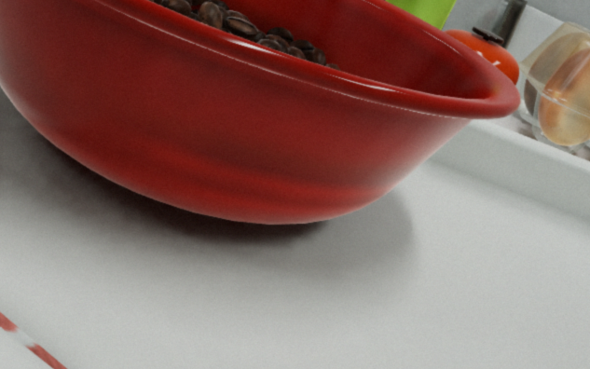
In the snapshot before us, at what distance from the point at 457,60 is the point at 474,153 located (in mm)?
73

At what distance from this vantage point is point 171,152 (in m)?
0.15

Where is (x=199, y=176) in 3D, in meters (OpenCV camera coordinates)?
(-0.021, -0.002, 0.151)

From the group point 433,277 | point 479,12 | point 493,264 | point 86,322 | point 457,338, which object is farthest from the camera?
point 479,12

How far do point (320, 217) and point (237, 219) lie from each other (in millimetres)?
21

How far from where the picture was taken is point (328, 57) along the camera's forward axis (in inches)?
10.18

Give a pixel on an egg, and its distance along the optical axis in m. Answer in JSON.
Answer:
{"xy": [579, 121], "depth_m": 0.414}

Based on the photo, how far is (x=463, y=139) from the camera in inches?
11.23

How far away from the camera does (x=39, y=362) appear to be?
10.0 cm

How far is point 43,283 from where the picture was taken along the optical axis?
134 mm

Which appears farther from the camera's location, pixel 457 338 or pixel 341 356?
pixel 457 338

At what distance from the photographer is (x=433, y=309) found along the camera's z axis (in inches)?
7.27

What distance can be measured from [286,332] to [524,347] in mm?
73

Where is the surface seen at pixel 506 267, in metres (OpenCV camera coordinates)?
(0.070, 0.028, 0.229)

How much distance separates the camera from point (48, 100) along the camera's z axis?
0.495 feet

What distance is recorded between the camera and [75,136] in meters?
0.15

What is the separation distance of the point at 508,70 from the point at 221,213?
34.0 cm

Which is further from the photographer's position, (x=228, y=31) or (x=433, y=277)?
(x=228, y=31)
